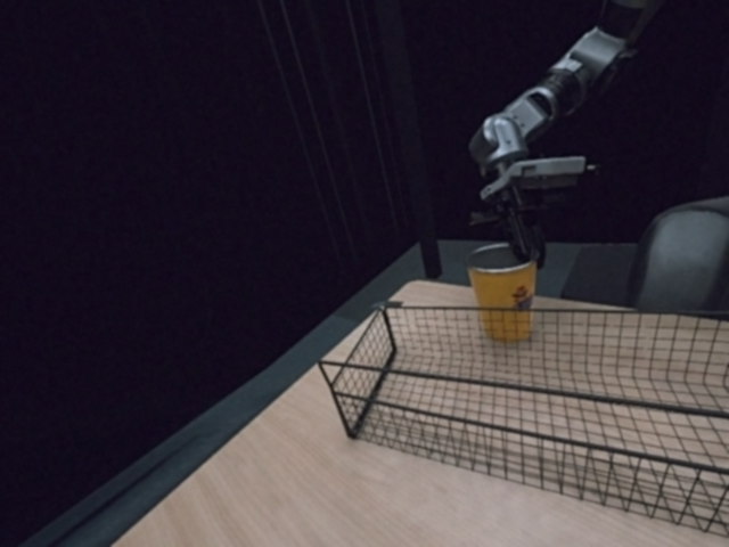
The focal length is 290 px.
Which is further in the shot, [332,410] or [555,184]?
[332,410]

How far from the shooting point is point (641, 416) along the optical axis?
10.50 inches

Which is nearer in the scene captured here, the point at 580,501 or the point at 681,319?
the point at 580,501

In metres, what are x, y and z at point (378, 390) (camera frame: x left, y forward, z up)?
(-0.018, 0.369, -0.147)

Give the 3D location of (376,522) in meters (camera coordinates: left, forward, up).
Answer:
(-0.010, 0.245, -0.208)

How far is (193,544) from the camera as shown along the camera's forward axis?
0.265 meters

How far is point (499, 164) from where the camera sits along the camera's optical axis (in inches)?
14.79

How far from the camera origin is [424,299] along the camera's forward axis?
538 millimetres

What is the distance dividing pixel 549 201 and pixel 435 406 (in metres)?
0.286

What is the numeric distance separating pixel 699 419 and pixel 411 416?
0.250m

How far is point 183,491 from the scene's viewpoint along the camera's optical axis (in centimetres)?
31.4

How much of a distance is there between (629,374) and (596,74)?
0.387 meters

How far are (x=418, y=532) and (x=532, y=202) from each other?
352mm

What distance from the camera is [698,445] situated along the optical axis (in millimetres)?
237

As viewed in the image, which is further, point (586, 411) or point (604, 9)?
point (604, 9)

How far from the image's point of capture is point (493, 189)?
37.4 cm

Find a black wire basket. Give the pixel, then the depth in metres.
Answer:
(706, 413), 0.150 metres

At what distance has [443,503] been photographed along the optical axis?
245 mm
